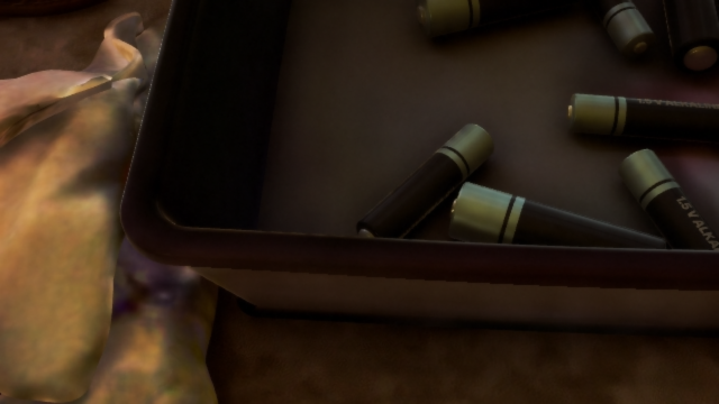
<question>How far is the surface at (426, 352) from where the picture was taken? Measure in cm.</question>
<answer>20.0 cm.</answer>
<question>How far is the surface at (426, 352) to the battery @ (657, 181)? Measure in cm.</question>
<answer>7.1 cm.</answer>
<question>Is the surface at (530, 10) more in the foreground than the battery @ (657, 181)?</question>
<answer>No.</answer>
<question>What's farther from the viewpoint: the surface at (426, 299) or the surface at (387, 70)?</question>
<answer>The surface at (387, 70).</answer>
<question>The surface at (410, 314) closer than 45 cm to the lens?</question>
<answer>Yes.</answer>
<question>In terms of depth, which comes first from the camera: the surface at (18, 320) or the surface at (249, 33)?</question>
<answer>The surface at (18, 320).</answer>
